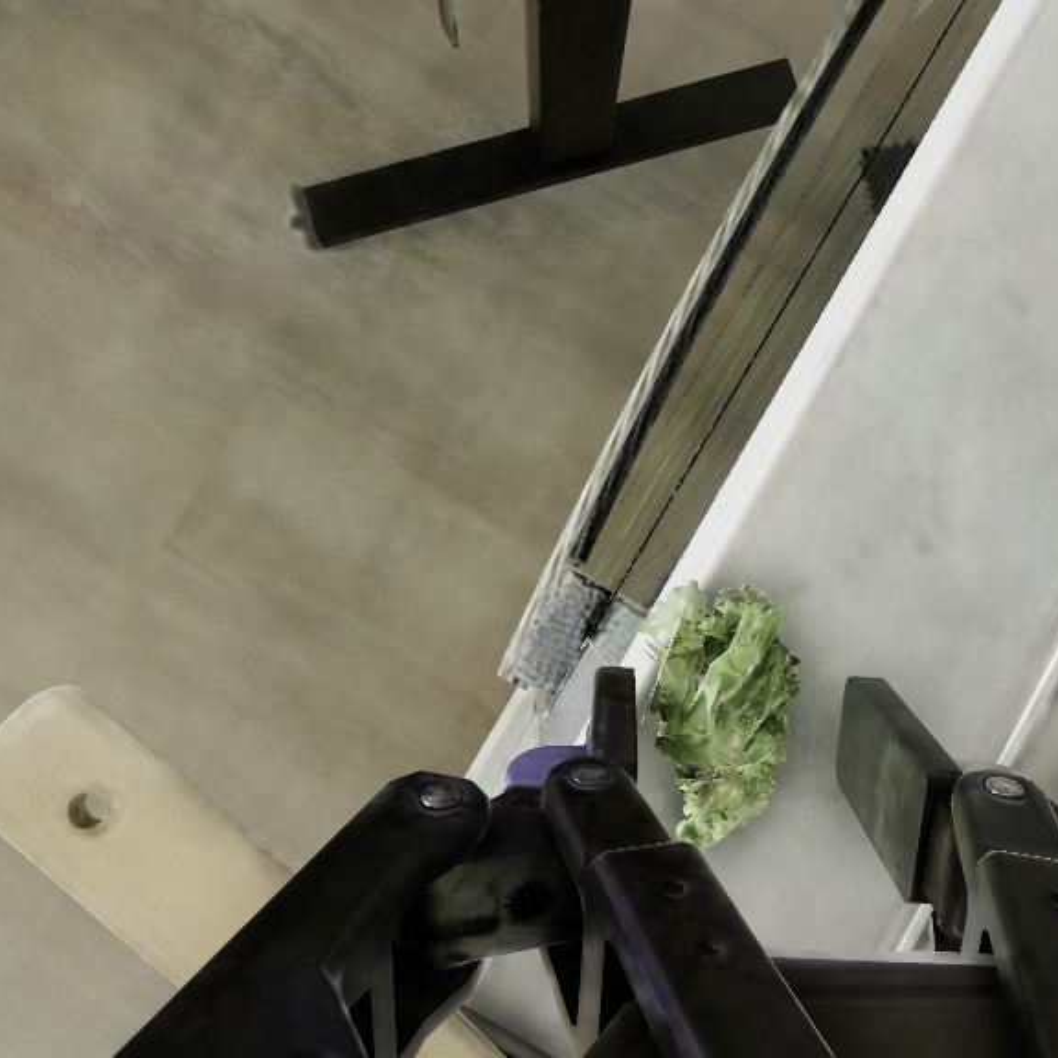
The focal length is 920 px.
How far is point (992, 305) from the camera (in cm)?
19.3
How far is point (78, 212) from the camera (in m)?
1.094
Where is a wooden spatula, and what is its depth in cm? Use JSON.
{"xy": [136, 856], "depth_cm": 15.8}
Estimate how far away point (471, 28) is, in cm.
114.4
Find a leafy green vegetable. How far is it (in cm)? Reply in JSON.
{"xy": [737, 717], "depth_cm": 16.2}
